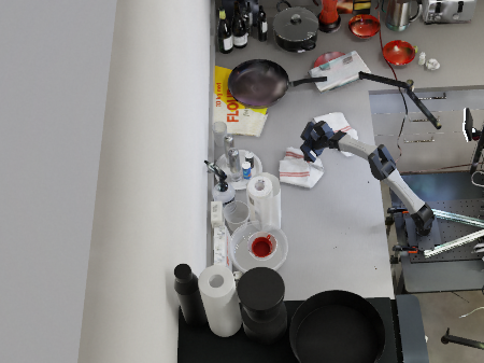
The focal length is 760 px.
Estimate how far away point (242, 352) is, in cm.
226.3
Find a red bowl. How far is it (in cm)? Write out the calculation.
Position in the image: (361, 27)
Edges: (348, 26), (380, 26)
Size in pixels = 380 - 348 = 32 px
Actual size ≈ 16.8 cm
Distance = focal length × actual size / size in pixels = 760 × 16.8 / 32 = 399.0 cm
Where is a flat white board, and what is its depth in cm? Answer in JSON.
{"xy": [353, 63], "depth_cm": 389.5}
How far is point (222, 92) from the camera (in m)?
3.87
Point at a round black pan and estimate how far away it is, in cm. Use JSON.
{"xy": [352, 335], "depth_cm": 227.1}
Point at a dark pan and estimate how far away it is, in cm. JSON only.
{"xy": [245, 83], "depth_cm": 390.9}
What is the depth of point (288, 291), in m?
3.29
